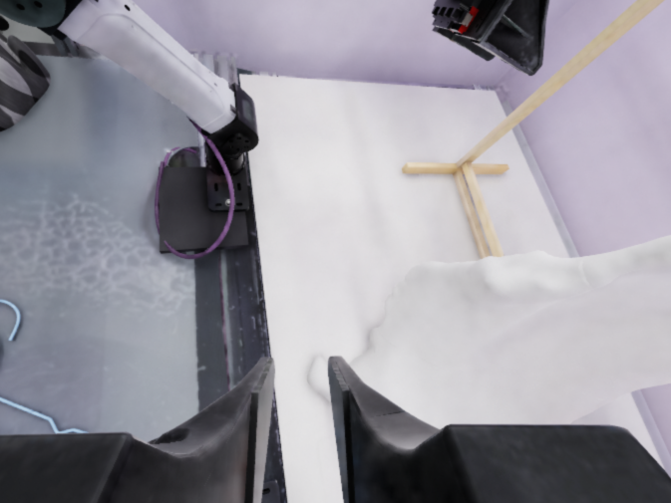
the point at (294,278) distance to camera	55.2 cm
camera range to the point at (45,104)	50.0 cm
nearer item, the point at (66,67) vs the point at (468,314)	the point at (468,314)
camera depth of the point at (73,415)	38.6 cm
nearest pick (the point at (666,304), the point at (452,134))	the point at (666,304)
